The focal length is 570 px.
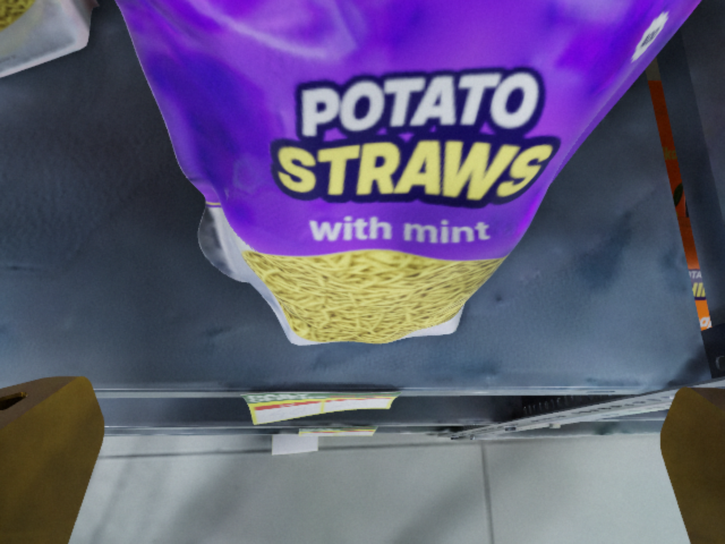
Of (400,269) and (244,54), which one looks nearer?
(244,54)

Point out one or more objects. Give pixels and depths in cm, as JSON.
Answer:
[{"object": "shelf label card", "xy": [356, 432], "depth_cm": 74.6}, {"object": "price card", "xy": [266, 410], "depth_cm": 37.4}]

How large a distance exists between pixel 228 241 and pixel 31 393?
0.192 m

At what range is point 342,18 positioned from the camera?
153 millimetres

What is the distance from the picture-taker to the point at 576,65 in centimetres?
15.8

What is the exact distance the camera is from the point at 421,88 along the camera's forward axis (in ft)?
0.540

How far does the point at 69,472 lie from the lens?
0.089 m

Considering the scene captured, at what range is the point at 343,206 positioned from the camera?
0.675 ft

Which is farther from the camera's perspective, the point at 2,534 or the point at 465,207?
the point at 465,207

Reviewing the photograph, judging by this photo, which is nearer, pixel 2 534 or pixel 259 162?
pixel 2 534

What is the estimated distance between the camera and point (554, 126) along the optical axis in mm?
173

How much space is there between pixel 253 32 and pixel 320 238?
88 mm

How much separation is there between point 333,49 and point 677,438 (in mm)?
123

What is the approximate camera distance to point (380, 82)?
0.162 meters

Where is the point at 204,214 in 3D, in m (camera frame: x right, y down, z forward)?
(-0.072, -0.026, 0.258)

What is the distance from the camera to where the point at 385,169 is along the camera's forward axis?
191 mm

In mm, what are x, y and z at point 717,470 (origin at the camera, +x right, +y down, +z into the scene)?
(50, 28, 81)

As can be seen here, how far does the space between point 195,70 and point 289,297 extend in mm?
128
